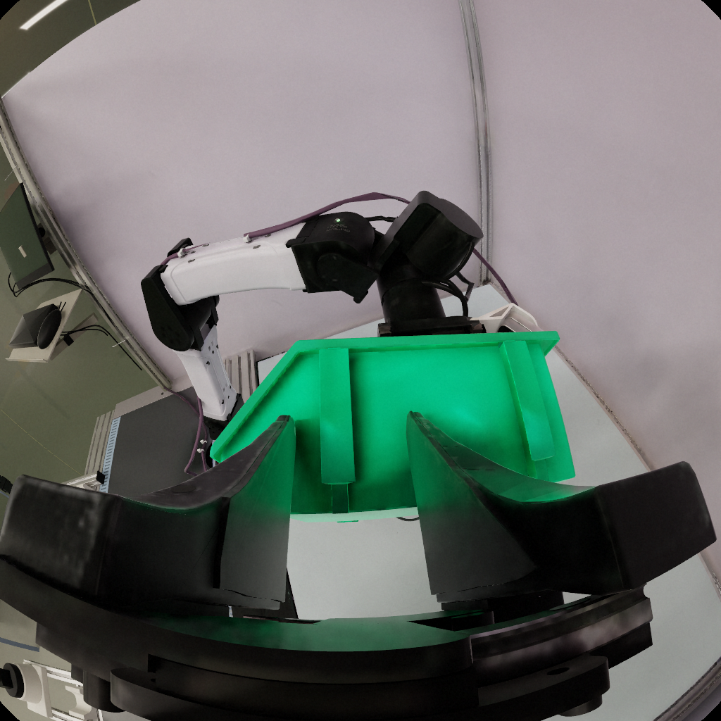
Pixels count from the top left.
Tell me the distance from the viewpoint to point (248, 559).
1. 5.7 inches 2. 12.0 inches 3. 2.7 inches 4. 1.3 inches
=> 3
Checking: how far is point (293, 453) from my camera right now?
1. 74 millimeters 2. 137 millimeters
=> 2
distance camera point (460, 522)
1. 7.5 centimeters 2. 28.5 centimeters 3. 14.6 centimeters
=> 1
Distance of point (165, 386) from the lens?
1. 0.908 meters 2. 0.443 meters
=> 1
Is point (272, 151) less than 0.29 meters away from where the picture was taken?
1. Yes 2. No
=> 2
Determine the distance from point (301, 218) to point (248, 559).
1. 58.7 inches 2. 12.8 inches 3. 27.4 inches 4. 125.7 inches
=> 2
